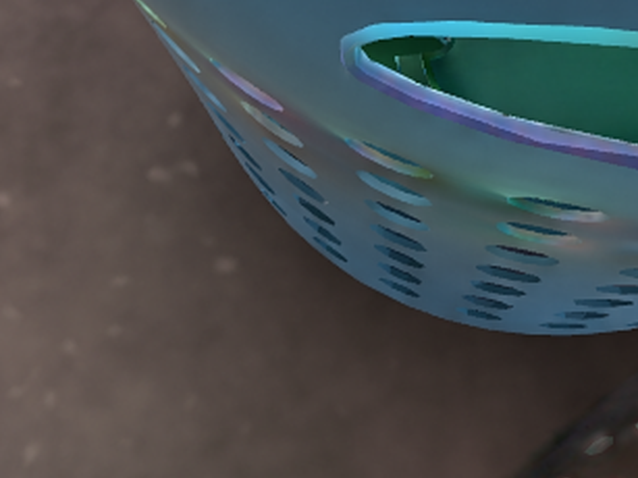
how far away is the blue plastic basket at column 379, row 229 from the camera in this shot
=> Roughly 33.2 cm from the viewpoint.
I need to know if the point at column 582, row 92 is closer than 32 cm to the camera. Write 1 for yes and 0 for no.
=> 1
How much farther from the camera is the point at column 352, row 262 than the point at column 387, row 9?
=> 28.5 cm farther.
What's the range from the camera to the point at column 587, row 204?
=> The point at column 587, row 204 sits about 21.3 cm away.
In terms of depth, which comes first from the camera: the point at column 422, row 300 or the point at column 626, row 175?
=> It looks like the point at column 626, row 175 is nearer.
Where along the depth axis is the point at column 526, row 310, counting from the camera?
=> 38.4 cm.
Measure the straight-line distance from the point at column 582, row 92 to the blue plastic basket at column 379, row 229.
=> Around 11.2 cm, point to point.
